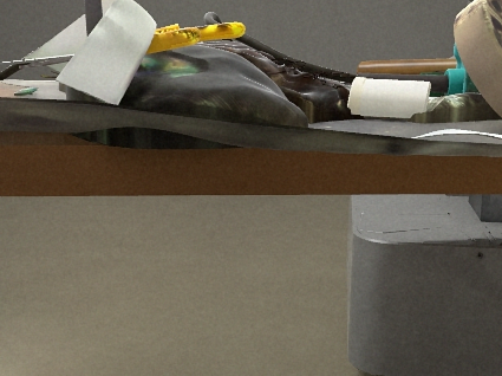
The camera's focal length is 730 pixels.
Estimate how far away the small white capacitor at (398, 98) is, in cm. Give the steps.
Physical span ≈ 5.6 cm
Opposite edges: (349, 95), (427, 100)
Span in pixels = √((427 − 349)² + (100 − 95)²) = 78 px
Depth = focal length × physical span ÷ span in pixels = 730 × 5.6 ÷ 78 = 52.4 cm
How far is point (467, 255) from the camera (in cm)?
94.3
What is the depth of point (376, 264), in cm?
95.6
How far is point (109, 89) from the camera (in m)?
0.385
